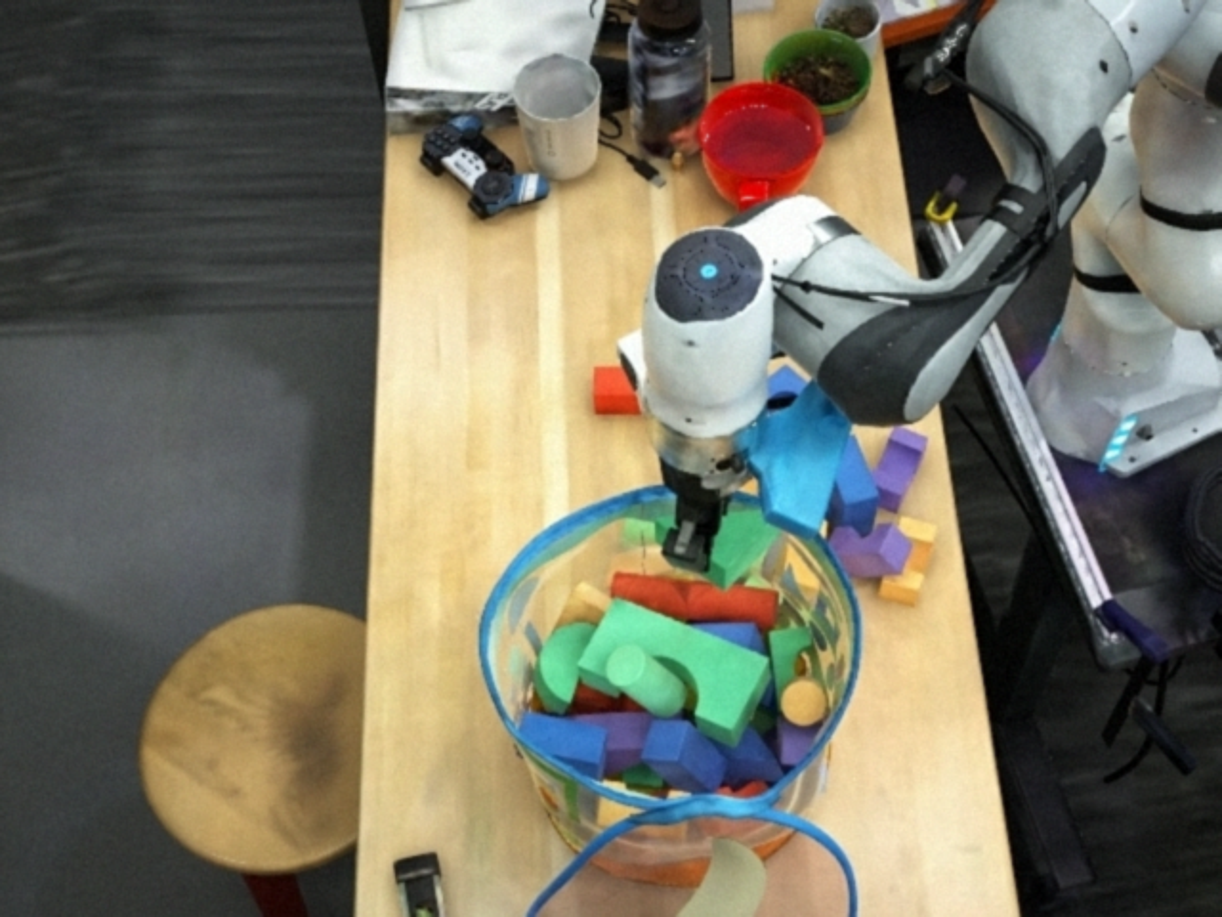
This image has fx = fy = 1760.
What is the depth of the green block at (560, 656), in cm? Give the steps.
Actual span ≈ 7.5 cm
Edge pixels: (546, 702), (572, 623)
Span in the image = √((572 − 546)² + (702 − 623)²) = 83 px
Depth = focal length × actual span ÷ span in the image = 1760 × 7.5 ÷ 83 = 159.0 cm
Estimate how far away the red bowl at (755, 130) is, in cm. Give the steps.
Actual span ≈ 14.0 cm
Edge pixels: (702, 161), (820, 121)
Span in the image = √((820 − 702)² + (161 − 121)²) = 125 px
Depth = focal length × actual span ÷ span in the image = 1760 × 14.0 ÷ 125 = 197.1 cm
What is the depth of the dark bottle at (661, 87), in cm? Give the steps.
Actual span ≈ 8.9 cm
Edge pixels: (630, 87), (709, 87)
Span in the image = 709 − 630 = 79 px
Depth = focal length × actual span ÷ span in the image = 1760 × 8.9 ÷ 79 = 198.3 cm
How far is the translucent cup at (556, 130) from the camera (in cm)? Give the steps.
Actual span ≈ 14.1 cm
Edge pixels: (556, 55), (556, 181)
Span in the image = 181 − 55 = 126 px
Depth = focal length × actual span ÷ span in the image = 1760 × 14.1 ÷ 126 = 197.0 cm
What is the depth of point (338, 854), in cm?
200.1
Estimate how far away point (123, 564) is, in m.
2.973
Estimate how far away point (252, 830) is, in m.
2.009
